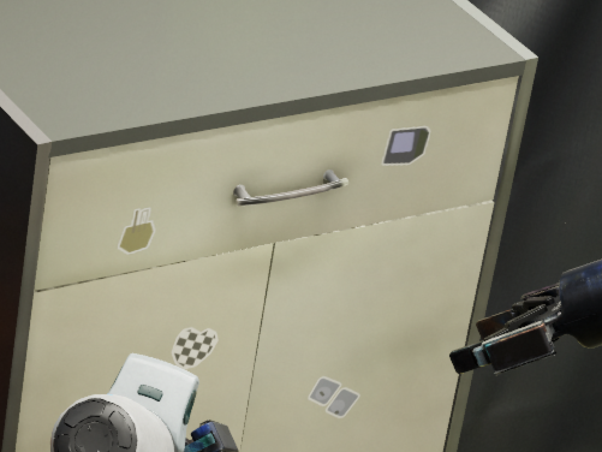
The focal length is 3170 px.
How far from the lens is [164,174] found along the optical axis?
2810 mm

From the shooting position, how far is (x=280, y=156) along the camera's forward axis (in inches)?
113.19

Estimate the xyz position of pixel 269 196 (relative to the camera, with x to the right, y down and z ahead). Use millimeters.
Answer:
(-28, -27, 2864)

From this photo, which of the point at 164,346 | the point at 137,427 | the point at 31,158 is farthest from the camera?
the point at 164,346

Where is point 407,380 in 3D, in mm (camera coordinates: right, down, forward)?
(105, 152, 3122)

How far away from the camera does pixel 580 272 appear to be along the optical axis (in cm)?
289.1

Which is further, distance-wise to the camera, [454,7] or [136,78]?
[454,7]

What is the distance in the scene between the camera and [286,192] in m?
2.87

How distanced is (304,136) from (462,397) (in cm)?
42.2

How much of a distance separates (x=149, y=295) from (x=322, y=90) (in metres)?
0.24

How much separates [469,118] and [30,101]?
44.7cm

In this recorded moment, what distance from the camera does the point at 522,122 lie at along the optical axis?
3019 mm

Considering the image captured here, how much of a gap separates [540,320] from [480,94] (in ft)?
0.76

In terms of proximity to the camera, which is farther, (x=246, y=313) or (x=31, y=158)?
(x=246, y=313)

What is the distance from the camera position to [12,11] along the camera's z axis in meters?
2.91

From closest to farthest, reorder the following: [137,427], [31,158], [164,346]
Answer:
[137,427], [31,158], [164,346]

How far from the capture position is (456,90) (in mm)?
2953

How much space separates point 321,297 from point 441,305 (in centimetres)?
15.2

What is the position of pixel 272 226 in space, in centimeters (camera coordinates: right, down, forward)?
(-2.7, 0.1, 291.5)

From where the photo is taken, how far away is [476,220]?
305.6 centimetres

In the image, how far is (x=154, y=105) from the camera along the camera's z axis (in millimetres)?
2799

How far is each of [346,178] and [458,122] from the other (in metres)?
0.14
